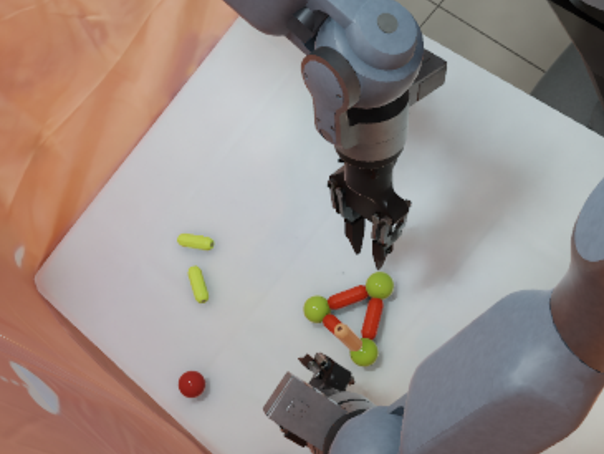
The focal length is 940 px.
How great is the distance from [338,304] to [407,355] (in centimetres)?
10.5

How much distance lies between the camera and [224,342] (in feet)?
3.938

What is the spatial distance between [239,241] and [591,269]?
0.751 metres

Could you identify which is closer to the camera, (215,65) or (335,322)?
(335,322)

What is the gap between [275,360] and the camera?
116.6 centimetres

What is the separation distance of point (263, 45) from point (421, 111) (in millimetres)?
263

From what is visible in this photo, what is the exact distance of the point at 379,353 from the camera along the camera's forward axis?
44.13 inches

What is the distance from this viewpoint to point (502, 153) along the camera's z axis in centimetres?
115.3

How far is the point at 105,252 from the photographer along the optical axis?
131.3cm

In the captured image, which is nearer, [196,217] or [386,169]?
[386,169]

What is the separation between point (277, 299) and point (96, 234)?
30.0 cm

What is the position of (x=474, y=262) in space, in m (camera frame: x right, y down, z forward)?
(0.207, 0.043, 1.118)

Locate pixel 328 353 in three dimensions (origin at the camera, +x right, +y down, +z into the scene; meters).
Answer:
(0.032, 0.155, 1.144)

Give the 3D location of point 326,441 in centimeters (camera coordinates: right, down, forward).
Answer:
(2.2, 18.9, 81.8)

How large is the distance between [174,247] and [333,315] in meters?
0.265

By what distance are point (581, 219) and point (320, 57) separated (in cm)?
30.7

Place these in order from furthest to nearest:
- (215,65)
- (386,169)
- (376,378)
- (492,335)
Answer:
1. (215,65)
2. (376,378)
3. (386,169)
4. (492,335)

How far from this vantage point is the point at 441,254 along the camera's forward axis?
1.136m

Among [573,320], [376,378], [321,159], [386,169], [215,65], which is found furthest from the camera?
[215,65]

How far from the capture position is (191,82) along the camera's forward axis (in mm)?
1360

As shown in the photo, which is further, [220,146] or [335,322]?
[220,146]

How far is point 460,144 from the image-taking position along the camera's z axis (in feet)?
3.861

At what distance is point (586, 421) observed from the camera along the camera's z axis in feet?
3.311
